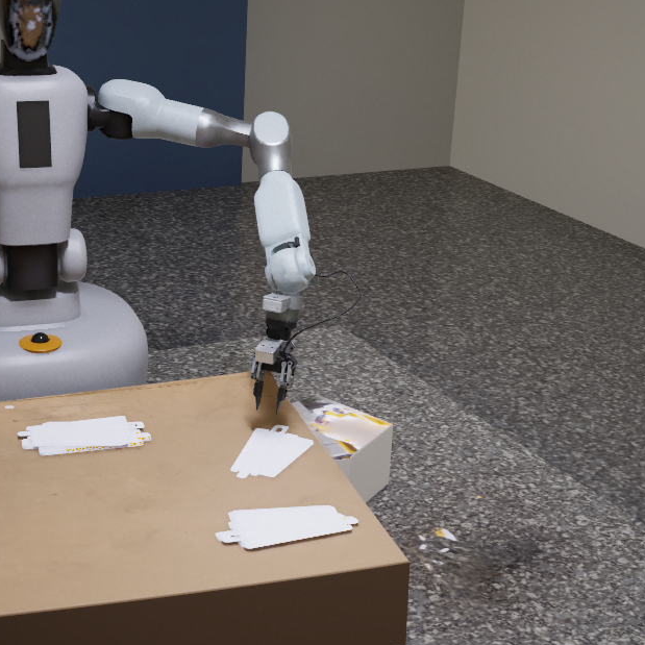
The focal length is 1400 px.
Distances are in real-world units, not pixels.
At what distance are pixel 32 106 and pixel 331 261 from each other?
1.88 metres

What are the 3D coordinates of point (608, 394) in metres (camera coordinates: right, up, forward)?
(0.781, -0.197, 3.816)

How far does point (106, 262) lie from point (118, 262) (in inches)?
1.47

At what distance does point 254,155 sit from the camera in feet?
10.05

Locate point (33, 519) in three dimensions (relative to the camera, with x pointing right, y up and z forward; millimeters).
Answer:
(-536, -366, 2594)

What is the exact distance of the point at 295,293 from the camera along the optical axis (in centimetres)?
295.6

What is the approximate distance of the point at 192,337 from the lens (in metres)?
4.00

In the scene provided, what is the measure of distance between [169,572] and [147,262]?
2279 millimetres

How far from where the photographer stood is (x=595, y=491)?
10.684 ft

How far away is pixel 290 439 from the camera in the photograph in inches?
116.80

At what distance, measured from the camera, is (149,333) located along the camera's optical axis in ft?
13.13

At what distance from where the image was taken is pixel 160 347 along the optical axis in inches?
153.98

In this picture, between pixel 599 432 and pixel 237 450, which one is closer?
pixel 237 450

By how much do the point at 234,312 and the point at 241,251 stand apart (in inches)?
23.14

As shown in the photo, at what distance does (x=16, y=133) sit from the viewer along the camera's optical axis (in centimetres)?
300.8

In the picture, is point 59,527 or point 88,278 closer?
point 59,527

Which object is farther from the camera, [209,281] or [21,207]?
[209,281]

